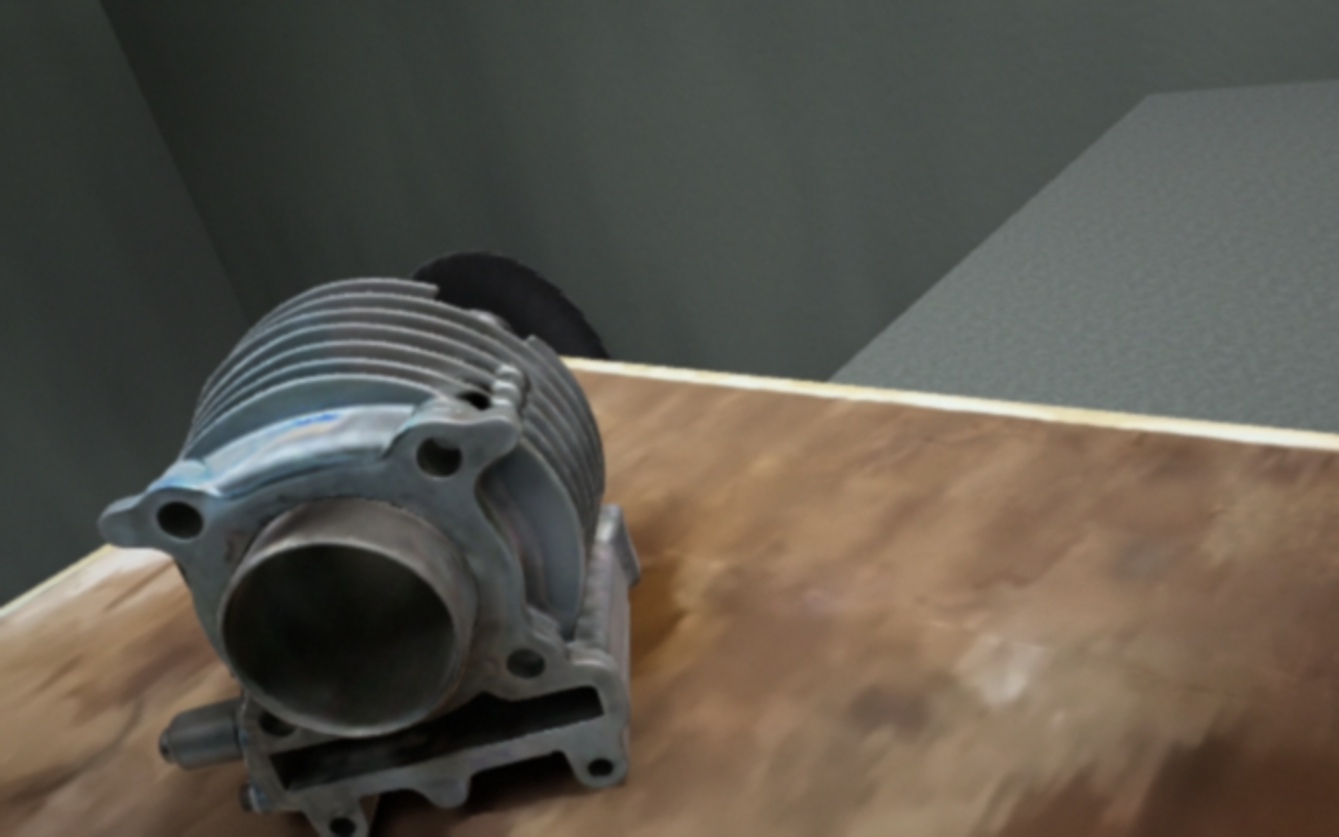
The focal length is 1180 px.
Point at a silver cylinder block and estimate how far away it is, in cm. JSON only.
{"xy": [394, 444], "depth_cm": 27.2}
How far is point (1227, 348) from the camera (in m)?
0.530
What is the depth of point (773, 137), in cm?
118.3
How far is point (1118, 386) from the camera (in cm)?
52.7
